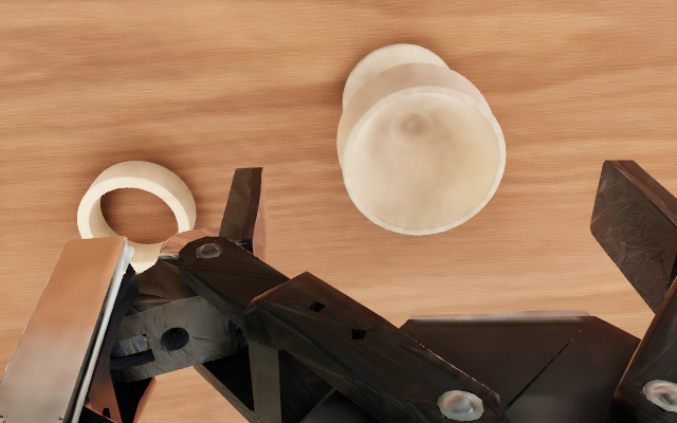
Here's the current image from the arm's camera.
Check whether the width of the wooden cup @ 414,118 is under 0.02 m. Return JSON. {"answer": false}
Where along the depth axis is the wooden ring @ 87,216, counting from the camera? Report lengths in m. Return JSON. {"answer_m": 0.230}
What's the distance from my viewpoint to the wooden cup @ 414,118? Report lengths in m. Return JSON. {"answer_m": 0.204}
